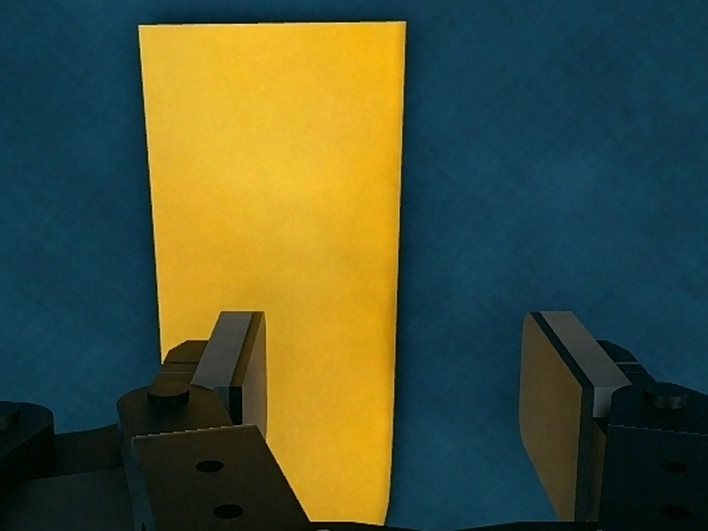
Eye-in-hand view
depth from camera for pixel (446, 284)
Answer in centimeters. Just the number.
19.4
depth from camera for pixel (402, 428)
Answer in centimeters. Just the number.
20.4
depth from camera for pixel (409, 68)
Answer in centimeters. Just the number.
17.9
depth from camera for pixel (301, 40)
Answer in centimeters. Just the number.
17.4
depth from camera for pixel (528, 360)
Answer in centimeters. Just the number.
16.4
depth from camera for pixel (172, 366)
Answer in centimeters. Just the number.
15.0
